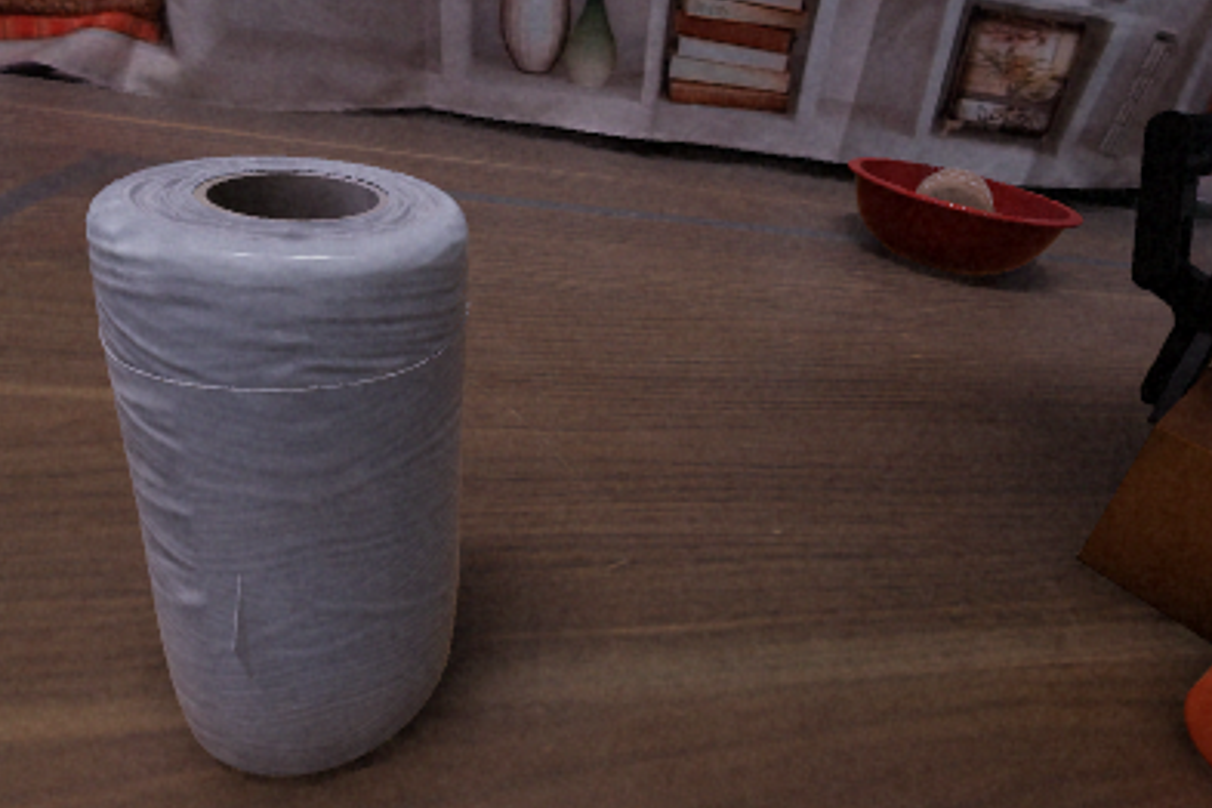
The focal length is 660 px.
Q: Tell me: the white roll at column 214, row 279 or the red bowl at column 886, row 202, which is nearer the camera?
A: the white roll
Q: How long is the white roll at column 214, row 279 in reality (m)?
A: about 0.104 metres
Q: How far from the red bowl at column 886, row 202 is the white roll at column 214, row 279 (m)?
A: about 0.442 metres
